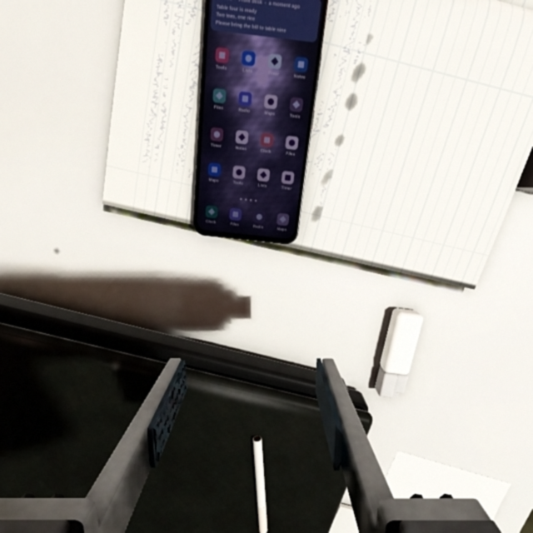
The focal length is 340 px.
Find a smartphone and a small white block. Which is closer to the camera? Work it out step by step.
Smartphone: at (237, 73), depth ~ 21.8 cm
Small white block: at (400, 348), depth ~ 27.0 cm
Depths: 21.8 < 27.0
Closer: smartphone
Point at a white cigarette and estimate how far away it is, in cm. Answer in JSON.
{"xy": [259, 449], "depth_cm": 25.3}
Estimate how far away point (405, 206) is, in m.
0.246
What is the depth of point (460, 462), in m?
0.313
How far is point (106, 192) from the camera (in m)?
0.246
